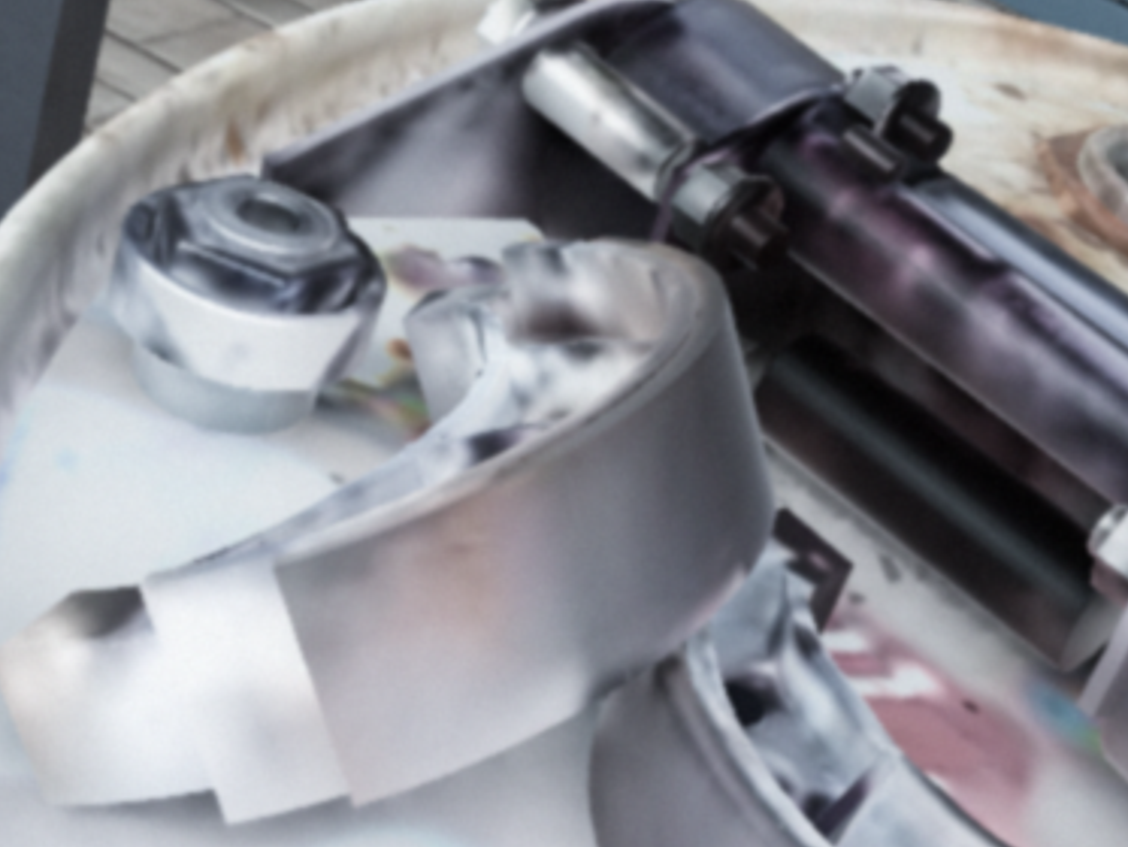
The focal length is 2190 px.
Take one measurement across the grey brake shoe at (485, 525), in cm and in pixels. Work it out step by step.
Physical size ≈ 8.6 cm
Endpoints: (153, 798), (734, 321)
Size in pixels = √((734 - 153)² + (798 - 321)²) = 752 px
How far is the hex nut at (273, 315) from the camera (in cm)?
28.7
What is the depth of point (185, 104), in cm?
34.9
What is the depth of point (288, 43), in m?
0.38
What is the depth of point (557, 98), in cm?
33.0
